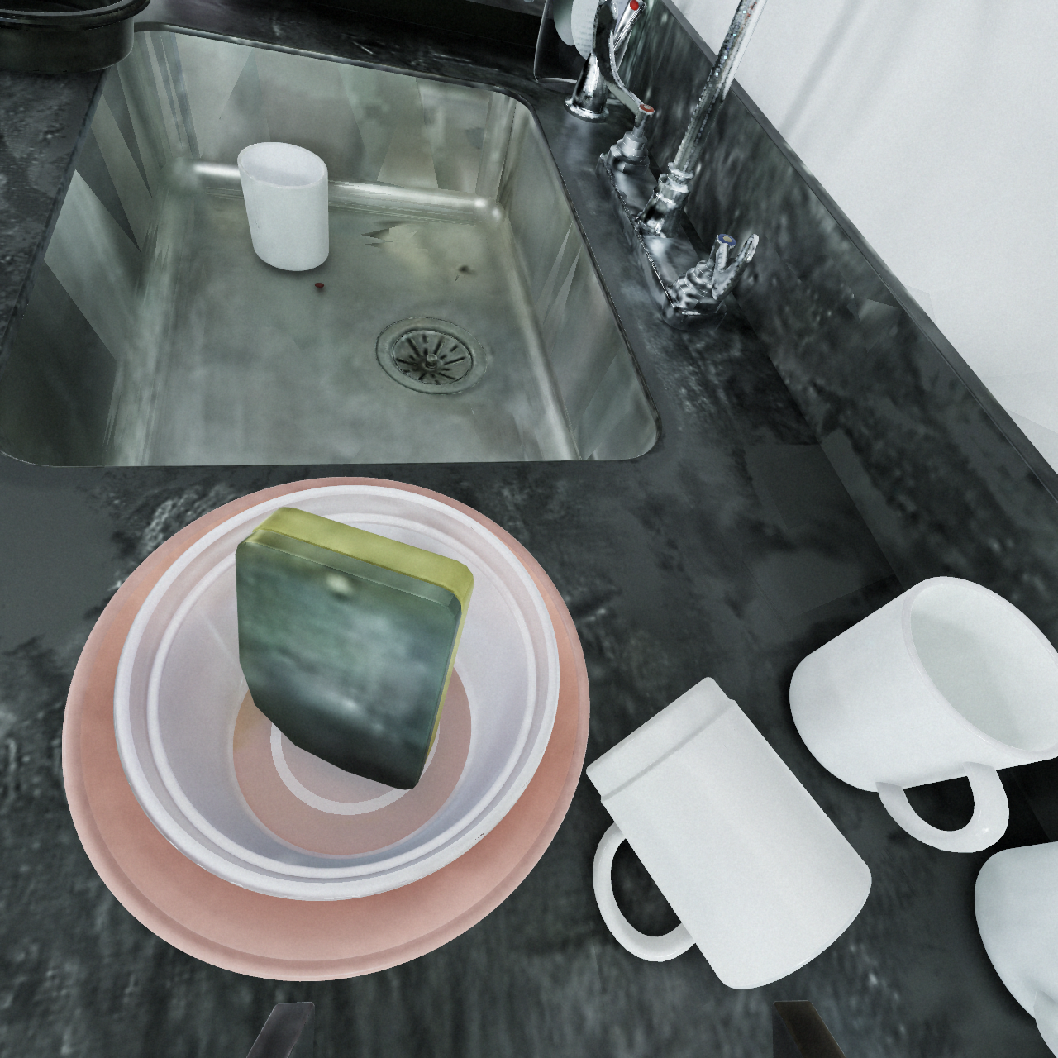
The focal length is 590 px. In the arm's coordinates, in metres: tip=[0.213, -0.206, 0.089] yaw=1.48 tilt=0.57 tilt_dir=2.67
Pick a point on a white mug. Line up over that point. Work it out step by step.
White mug: pixel (764, 869)
Where the gripper would land: (461, 967)
Error right in the picture ≈ 0.092 m
Error up in the picture ≈ 0.028 m
Picture right, in the arm's axes = (cos(yaw), sin(yaw)) = (cos(1.48), sin(1.48)) = (0.091, 0.996)
Picture up, in the arm's axes = (-sin(yaw), cos(yaw)) = (-0.996, 0.091)
Move = error right · picture right + error up · picture up = 0.092 · (0.091, 0.996) + 0.028 · (-0.996, 0.091) = (-0.020, 0.094) m
New position = tip + move = (0.213, -0.206) + (-0.020, 0.094) = (0.193, -0.112) m
Length of the move = √((-0.020)² + 0.094²) = 0.096 m
Lined up already (within 0.02 m)? 0.096 ≥ 0.02, so no
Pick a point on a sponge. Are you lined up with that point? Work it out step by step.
Sponge: pixel (319, 616)
Where the gripper would land: (461, 967)
Error right in the picture ≈ -0.062 m
Error up in the picture ≈ 0.089 m
Picture right, in the arm's axes = (cos(yaw), sin(yaw)) = (cos(1.48), sin(1.48)) = (0.091, 0.996)
Picture up, in the arm's axes = (-sin(yaw), cos(yaw)) = (-0.996, 0.091)
Move = error right · picture right + error up · picture up = -0.062 · (0.091, 0.996) + 0.089 · (-0.996, 0.091) = (-0.094, -0.054) m
New position = tip + move = (0.213, -0.206) + (-0.094, -0.054) = (0.119, -0.260) m
Length of the move = √((-0.094)² + (-0.054)²) = 0.108 m
Lined up (within 0.02 m)? 0.108 ≥ 0.02, so no
